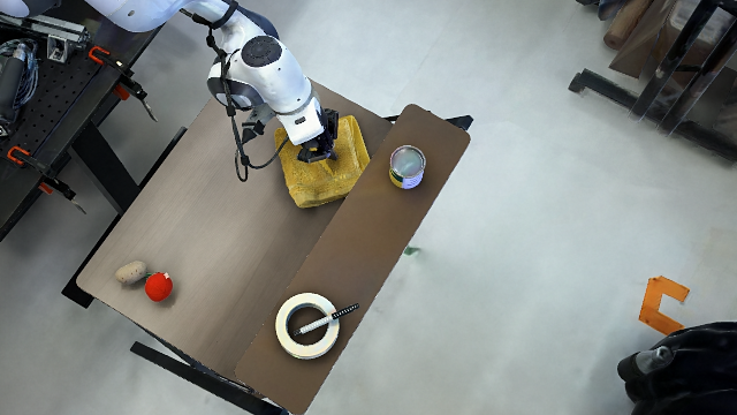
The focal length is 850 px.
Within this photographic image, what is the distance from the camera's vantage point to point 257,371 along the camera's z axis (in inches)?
58.99

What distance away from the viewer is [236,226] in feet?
5.677

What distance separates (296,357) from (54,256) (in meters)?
1.218

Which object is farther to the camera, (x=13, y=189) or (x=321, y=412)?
(x=321, y=412)

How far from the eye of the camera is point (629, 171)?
8.361 ft

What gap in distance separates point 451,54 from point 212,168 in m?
1.153

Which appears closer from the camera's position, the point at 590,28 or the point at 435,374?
the point at 435,374

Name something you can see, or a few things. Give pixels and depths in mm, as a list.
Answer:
- red tomato (158, 287): 1633 mm

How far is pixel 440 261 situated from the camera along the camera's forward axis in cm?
244.6

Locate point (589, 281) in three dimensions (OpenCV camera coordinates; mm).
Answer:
(628, 212, 2428)

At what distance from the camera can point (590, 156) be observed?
8.414ft

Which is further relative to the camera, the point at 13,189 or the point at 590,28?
the point at 590,28

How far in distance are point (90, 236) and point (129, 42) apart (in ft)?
2.778

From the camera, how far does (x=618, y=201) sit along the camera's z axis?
99.00 inches

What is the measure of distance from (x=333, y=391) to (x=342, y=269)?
843 millimetres

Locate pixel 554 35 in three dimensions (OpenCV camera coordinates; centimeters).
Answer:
(59.1, -54.7, 271.0)

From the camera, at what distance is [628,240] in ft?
8.112

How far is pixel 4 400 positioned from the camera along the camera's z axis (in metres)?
2.300
